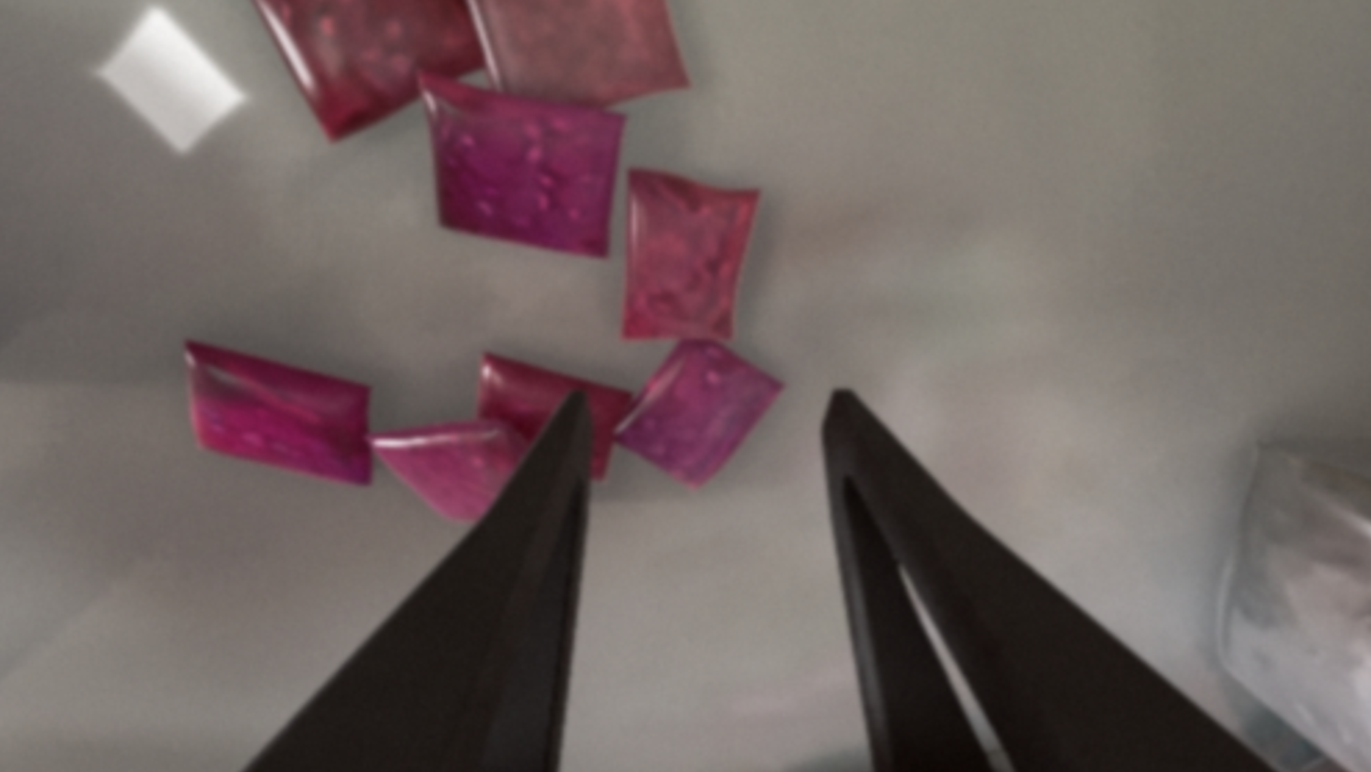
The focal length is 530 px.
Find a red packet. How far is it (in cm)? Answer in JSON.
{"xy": [664, 245], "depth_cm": 13.5}
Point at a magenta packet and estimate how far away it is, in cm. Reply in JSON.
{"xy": [537, 170], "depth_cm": 12.1}
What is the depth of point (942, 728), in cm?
7.9
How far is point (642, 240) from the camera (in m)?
0.136
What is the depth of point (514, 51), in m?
0.119
